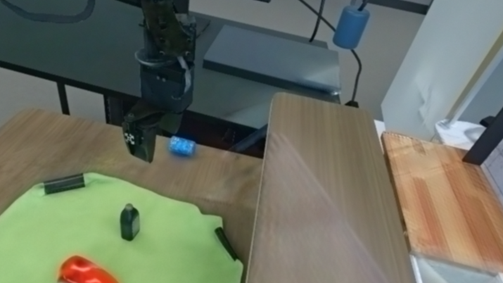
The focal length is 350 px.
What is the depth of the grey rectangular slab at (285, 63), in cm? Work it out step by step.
Physical size ≈ 36.0 cm
Edge pixels: (211, 45), (340, 77)
Apparent size = √((340 - 211)² + (77 - 45)²) = 133 px
Distance = focal length · physical size / apparent size = 350 · 36.0 / 133 = 94.7 cm
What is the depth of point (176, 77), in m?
0.315
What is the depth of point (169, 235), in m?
0.412
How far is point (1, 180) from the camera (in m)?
0.444
